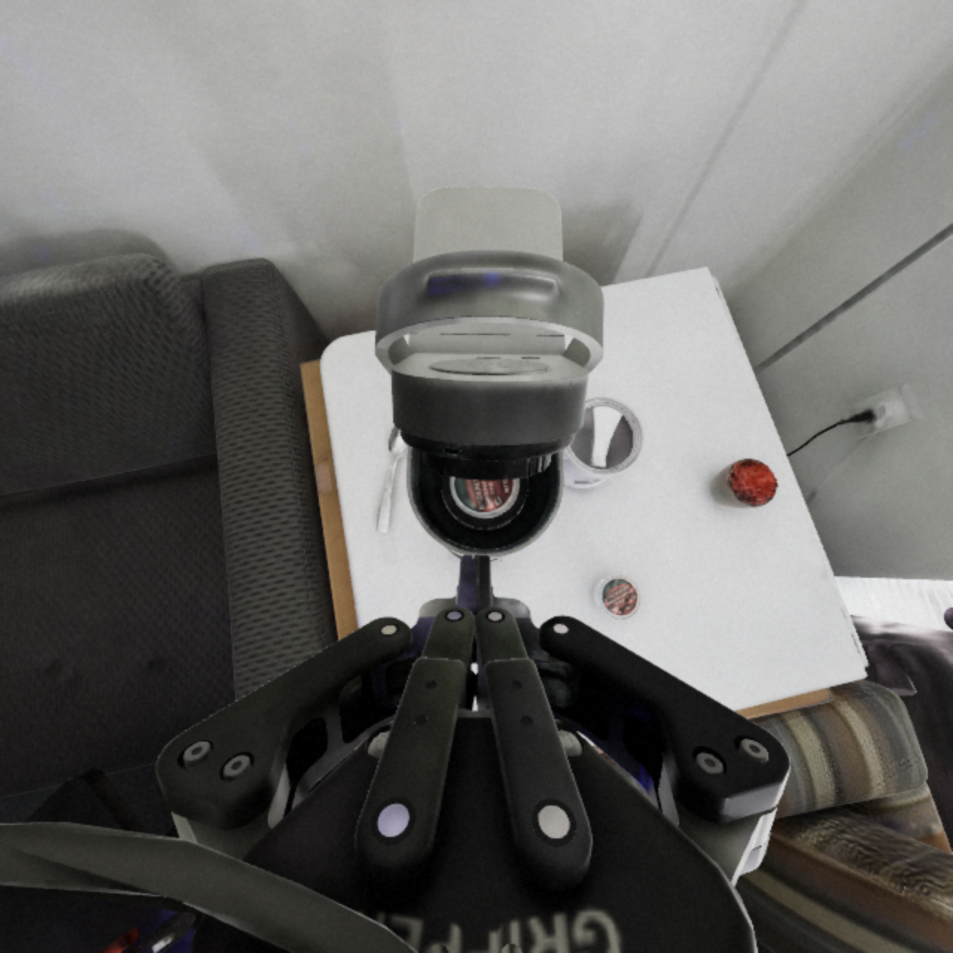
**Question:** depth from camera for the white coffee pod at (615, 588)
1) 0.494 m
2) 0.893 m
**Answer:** 1

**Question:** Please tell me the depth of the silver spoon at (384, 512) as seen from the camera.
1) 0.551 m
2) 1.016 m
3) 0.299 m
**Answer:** 1

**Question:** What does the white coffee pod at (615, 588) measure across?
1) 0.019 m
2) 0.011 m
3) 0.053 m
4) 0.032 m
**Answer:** 3

